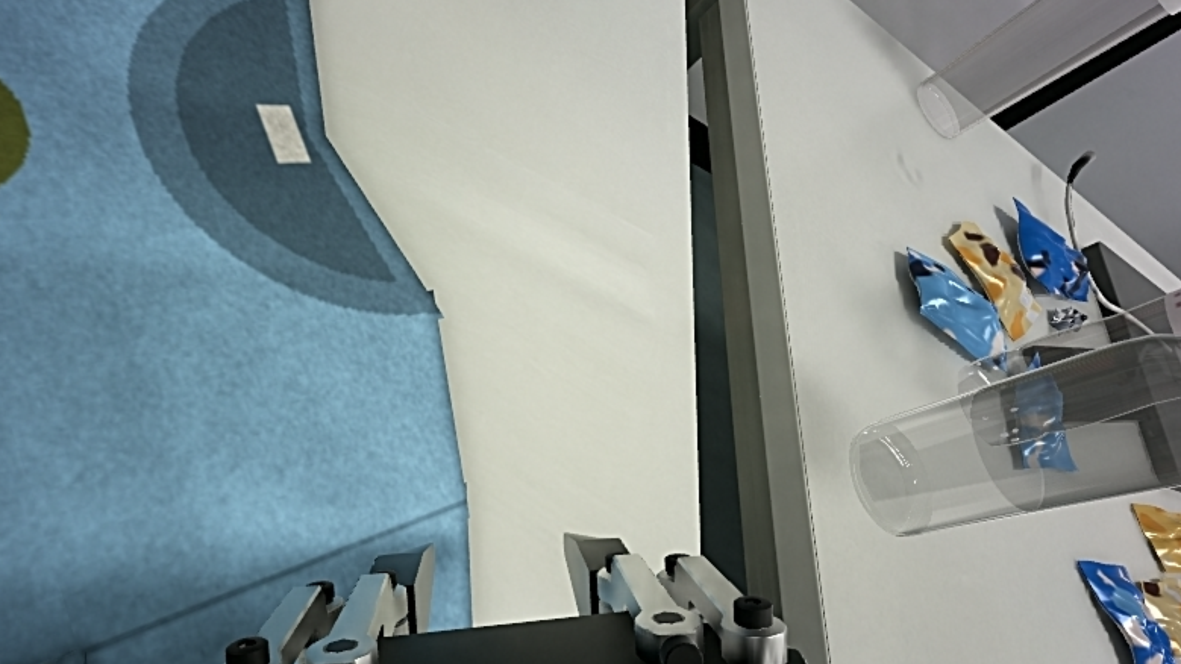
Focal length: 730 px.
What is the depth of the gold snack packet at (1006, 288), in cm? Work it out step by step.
Physical span ≈ 10.7 cm
Edge pixels: (964, 221), (1030, 327)
Apparent span = sqrt((1030 - 964)^2 + (327 - 221)^2) = 125 px
Depth = focal length * physical span / apparent span = 730 * 10.7 / 125 = 62.5 cm
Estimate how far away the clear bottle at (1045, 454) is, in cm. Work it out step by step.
Physical span ≈ 6.3 cm
Edge pixels: (1025, 373), (1059, 509)
Apparent span = sqrt((1059 - 1025)^2 + (509 - 373)^2) = 140 px
Depth = focal length * physical span / apparent span = 730 * 6.3 / 140 = 32.9 cm
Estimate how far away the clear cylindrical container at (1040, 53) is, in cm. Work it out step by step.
Physical span ≈ 6.0 cm
Edge pixels: (1015, 15), (1056, 78)
Apparent span = sqrt((1056 - 1015)^2 + (78 - 15)^2) = 75 px
Depth = focal length * physical span / apparent span = 730 * 6.0 / 75 = 58.4 cm
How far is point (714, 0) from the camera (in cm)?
58.6
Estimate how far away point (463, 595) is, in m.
0.240
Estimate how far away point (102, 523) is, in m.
0.190
